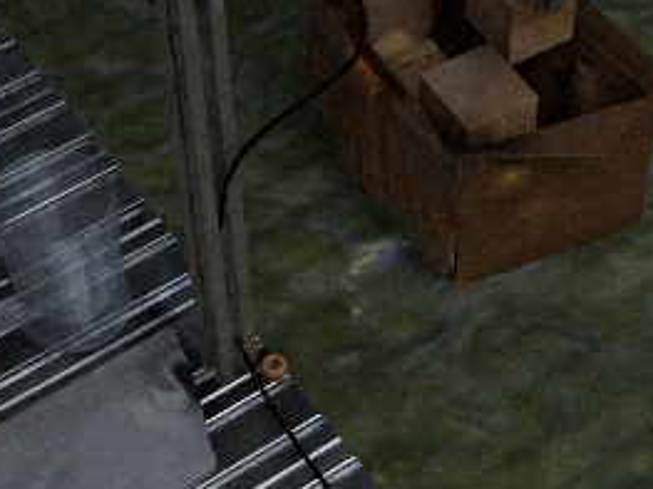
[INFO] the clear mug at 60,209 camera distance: 1.38 m
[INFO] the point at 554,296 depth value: 1.41 m
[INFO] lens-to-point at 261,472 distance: 1.32 m
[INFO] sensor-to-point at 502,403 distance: 1.35 m
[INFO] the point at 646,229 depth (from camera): 1.44 m
